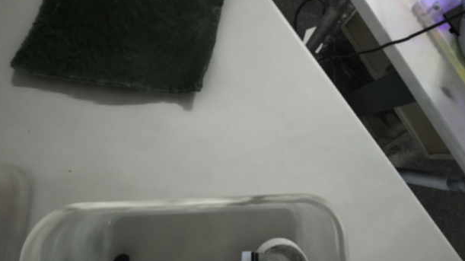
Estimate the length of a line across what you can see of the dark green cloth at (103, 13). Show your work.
True size ≈ 14.4 cm
Edge pixels: (40, 4), (217, 30)
Size in pixels = sqrt((217 - 40)^2 + (30 - 4)^2) = 179 px
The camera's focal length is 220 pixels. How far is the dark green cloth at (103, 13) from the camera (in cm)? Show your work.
Depth = focal length * true size / size in pixels = 220 * 14.4 / 179 = 17.7 cm
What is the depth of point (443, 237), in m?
0.19
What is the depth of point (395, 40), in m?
0.37
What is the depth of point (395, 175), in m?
0.19
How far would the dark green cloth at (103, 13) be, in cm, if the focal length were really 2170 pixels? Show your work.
Depth = focal length * true size / size in pixels = 2170 * 14.4 / 179 = 174.6 cm
